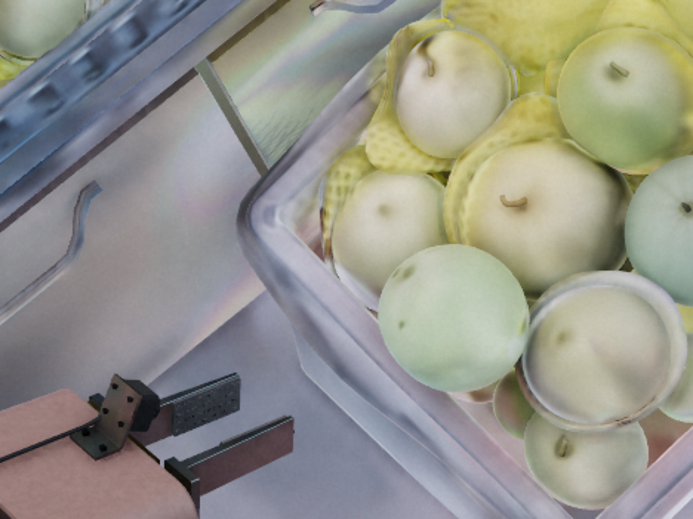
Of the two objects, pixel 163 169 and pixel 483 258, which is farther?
pixel 163 169

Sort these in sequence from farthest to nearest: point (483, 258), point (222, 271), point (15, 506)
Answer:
point (222, 271)
point (483, 258)
point (15, 506)

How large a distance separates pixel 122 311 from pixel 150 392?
66.5cm

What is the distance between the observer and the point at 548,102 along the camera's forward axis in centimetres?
161.2

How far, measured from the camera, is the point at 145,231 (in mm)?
1870

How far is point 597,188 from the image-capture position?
158.3 centimetres

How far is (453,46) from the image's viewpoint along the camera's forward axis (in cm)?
160.8

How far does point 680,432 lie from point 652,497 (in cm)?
17.9

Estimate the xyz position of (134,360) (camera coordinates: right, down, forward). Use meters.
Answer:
(-0.198, 0.094, 2.213)

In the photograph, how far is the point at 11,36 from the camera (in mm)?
1454

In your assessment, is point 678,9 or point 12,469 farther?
point 678,9

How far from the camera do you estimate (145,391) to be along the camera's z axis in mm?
1370

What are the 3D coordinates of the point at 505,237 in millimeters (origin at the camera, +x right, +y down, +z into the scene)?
(106, -15, 1581)

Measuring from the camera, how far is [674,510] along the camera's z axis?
1.605 meters

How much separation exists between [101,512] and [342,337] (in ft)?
1.125

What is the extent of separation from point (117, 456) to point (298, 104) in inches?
22.10

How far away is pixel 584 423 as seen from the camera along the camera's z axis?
1578 millimetres

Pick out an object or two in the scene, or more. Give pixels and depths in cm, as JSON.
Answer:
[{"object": "grey metal display rail", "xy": [138, 14], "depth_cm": 151.6}, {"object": "pale green melon", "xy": [449, 336], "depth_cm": 152.6}]
